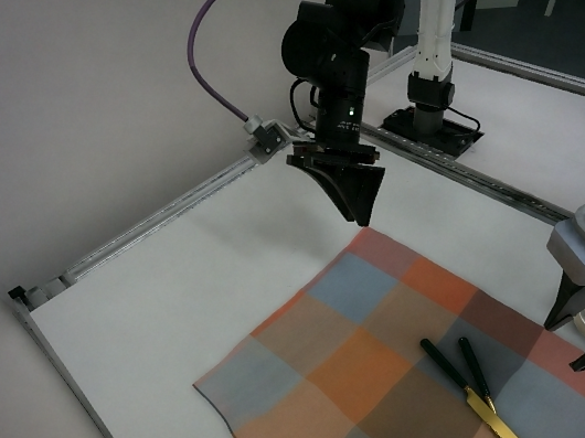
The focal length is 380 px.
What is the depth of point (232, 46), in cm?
73.4
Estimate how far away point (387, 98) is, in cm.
96.7
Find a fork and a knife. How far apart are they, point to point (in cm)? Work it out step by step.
Fork: at (474, 365), depth ≈ 50.5 cm
Knife: at (495, 424), depth ≈ 45.9 cm
Gap across the image ≈ 5.8 cm
Depth gap = 50.5 − 45.9 = 4.6 cm
Distance = √(gap across the image² + depth gap²) = √(5.8² + 4.6²) = 7.4 cm
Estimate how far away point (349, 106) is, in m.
0.444
